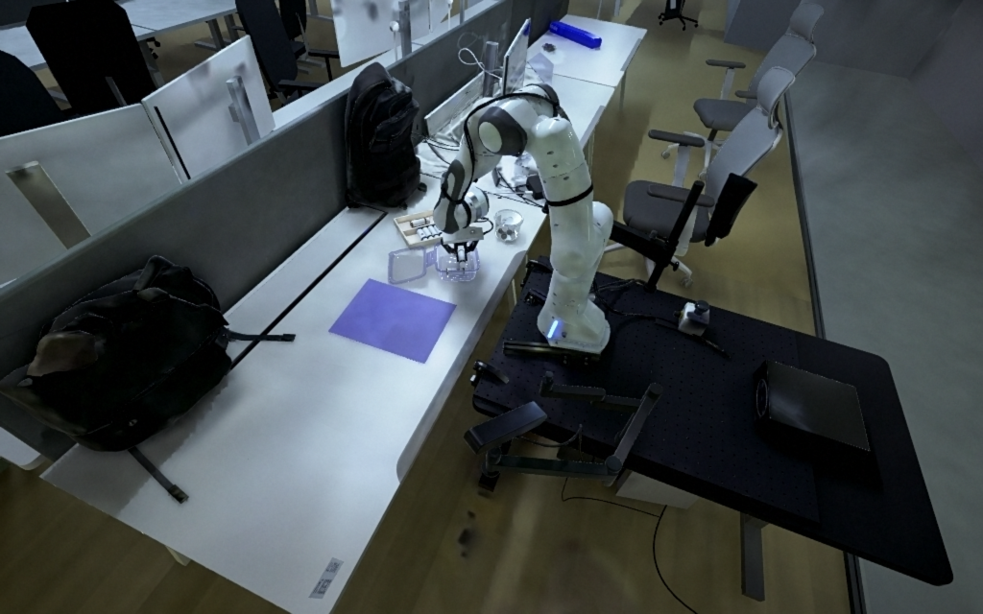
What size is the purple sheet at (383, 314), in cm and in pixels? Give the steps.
Actual size: about 32.4 cm
Endpoints: (349, 303), (440, 334)
Size in pixels = sqrt((440 - 349)^2 + (334 - 303)^2) = 96 px
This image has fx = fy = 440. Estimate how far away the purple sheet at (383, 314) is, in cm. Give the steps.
Distance = focal length * actual size / size in pixels = 440 * 32.4 / 96 = 148.5 cm
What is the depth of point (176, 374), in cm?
107.7
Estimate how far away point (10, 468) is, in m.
1.708
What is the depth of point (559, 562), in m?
1.631
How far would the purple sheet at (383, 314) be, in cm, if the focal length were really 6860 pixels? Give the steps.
Distance = focal length * actual size / size in pixels = 6860 * 32.4 / 96 = 2315.2 cm
